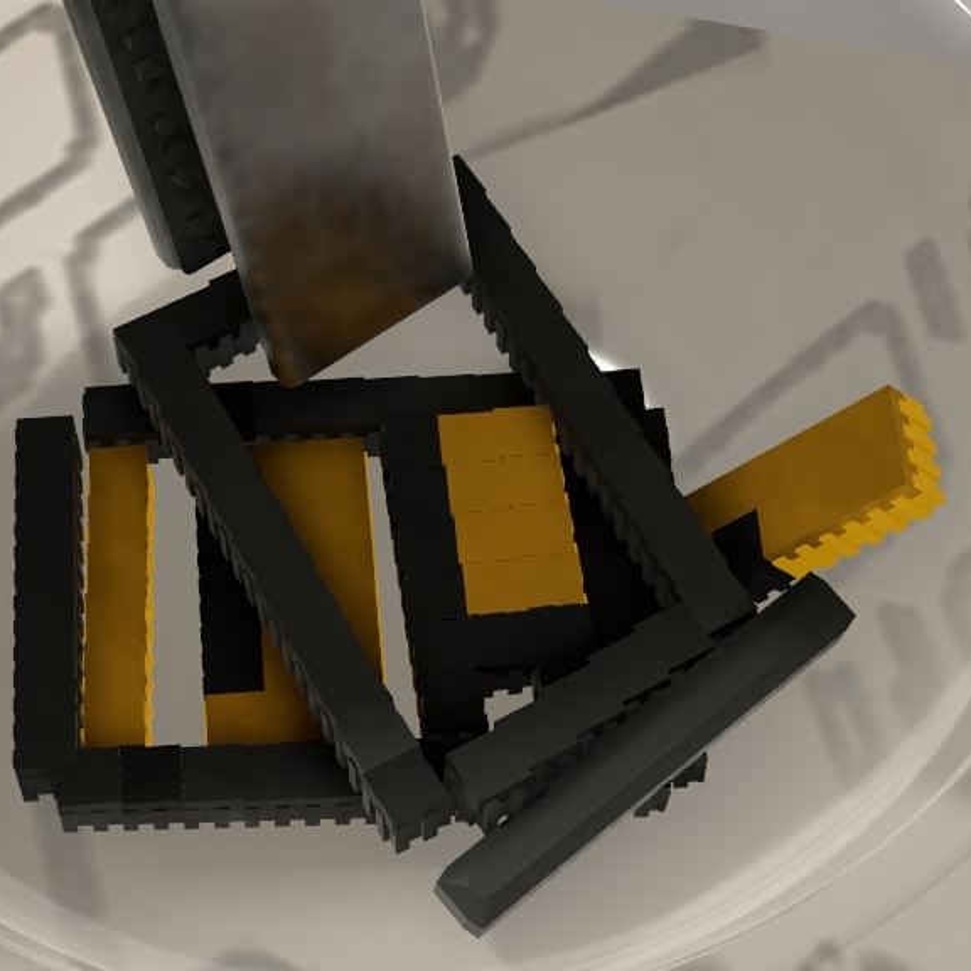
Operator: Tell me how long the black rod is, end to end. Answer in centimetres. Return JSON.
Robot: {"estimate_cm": 5.3}
